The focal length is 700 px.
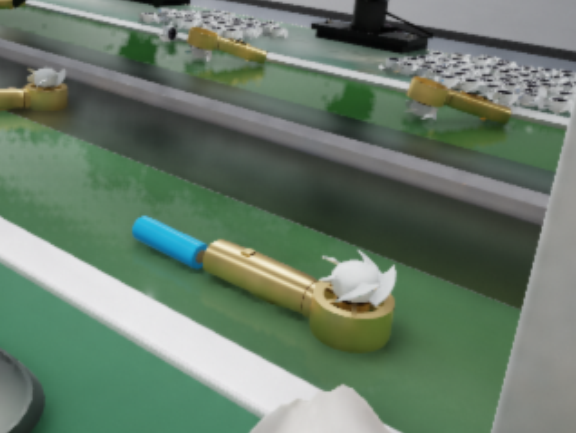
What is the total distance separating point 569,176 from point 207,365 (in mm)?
209

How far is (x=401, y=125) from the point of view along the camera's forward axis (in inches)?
33.15

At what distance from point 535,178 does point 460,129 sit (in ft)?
0.53

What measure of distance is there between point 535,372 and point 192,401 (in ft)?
0.54

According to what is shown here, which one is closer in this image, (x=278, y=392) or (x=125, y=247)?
(x=278, y=392)

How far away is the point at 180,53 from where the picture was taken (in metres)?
1.13

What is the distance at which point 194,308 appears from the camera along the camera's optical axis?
1.397ft

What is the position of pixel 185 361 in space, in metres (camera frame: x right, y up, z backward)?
(-0.052, -0.073, -0.360)

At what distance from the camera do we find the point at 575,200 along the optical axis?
217 millimetres

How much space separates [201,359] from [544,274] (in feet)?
0.63

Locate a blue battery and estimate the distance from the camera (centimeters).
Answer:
[182,252], 46.5 centimeters

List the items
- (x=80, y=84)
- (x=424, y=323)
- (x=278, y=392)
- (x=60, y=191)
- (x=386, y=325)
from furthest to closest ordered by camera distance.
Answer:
(x=80, y=84), (x=60, y=191), (x=424, y=323), (x=386, y=325), (x=278, y=392)

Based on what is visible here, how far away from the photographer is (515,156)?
2.522 ft

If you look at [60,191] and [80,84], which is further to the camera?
[80,84]

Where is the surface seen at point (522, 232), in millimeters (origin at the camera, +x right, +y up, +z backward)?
(188, -13, -579)

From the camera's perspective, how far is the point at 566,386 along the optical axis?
0.781 feet

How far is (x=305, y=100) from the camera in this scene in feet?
3.00

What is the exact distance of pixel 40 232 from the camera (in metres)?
0.50
